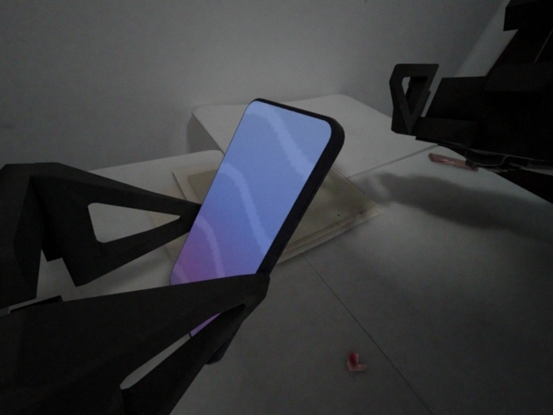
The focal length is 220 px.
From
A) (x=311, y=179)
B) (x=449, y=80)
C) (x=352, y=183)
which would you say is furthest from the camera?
(x=352, y=183)

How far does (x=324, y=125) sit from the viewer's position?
0.09 metres

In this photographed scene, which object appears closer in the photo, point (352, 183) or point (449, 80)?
point (449, 80)

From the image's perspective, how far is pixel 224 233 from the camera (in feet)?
0.40

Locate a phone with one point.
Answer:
(281, 167)

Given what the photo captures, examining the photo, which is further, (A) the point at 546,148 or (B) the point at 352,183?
(B) the point at 352,183

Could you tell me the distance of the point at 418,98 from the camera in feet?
0.71

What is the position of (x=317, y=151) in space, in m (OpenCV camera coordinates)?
(0.017, -0.023, 0.090)

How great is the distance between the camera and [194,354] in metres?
0.08

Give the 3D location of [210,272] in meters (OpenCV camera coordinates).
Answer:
(-0.037, 0.036, 0.123)

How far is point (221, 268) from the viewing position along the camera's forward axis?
4.59 inches

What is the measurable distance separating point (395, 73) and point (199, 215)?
0.621 ft

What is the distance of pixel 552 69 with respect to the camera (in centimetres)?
16.1

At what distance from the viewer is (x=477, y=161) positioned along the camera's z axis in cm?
25.7

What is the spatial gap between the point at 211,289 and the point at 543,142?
0.742 ft

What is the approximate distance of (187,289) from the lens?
68 millimetres

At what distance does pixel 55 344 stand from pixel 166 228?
103 millimetres

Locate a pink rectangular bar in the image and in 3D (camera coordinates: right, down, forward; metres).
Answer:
[459,162], at (0.454, -0.111, 0.544)

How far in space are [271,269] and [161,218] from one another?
0.24m
